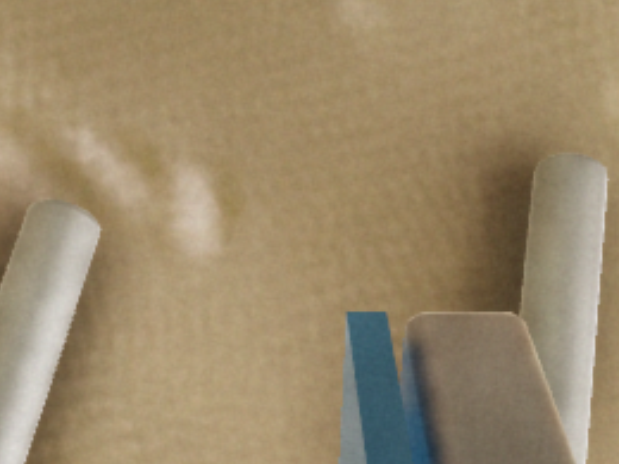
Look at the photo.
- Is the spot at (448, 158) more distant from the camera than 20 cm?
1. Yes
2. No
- 2
